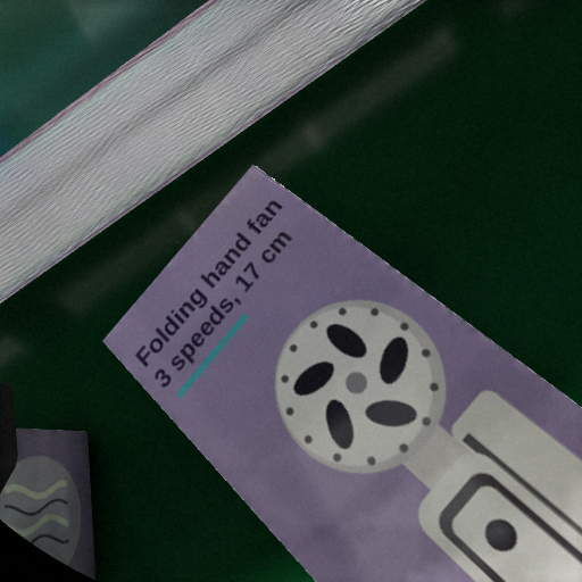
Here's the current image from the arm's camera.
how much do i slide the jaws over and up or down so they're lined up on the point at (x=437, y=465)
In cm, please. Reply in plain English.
Aiming the tool tip at the point at (x=437, y=465) without moving forward requires 3.5 centimetres to the right and 3.0 centimetres down.
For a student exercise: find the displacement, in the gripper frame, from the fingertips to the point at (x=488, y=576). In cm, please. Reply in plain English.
Your fingertips get to the point at (x=488, y=576) if you move the hand 4.5 centimetres to the right, 5.2 centimetres down and 3.2 centimetres forward.
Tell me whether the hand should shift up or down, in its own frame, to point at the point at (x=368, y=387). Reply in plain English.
In the gripper's frame, the vertical direction toward the point at (x=368, y=387) is down.
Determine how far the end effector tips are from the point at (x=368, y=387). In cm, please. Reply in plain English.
The gap between the jaw tips and the point at (x=368, y=387) is about 6.3 centimetres.
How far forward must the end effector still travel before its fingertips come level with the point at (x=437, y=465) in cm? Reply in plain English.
Only counting the approach direction, the point at (x=437, y=465) is forward of the fingertip plane by 4.5 centimetres.
